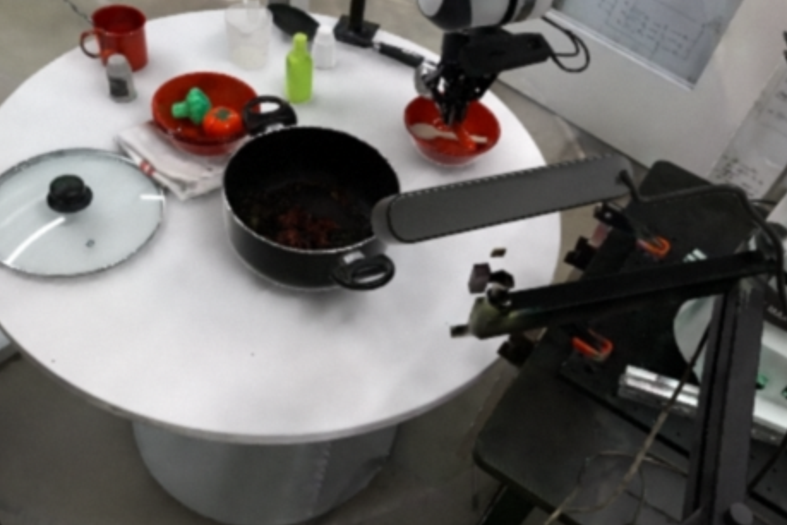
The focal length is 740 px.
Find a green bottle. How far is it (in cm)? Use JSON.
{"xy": [302, 62], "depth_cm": 121.7}
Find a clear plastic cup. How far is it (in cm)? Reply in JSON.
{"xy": [251, 52], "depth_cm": 128.7}
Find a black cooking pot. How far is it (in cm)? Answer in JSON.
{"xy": [345, 155], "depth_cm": 111.4}
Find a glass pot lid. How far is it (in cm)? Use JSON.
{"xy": [100, 218], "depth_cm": 101.5}
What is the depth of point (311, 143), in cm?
110.7
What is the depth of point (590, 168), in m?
0.470
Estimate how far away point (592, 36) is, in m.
2.335
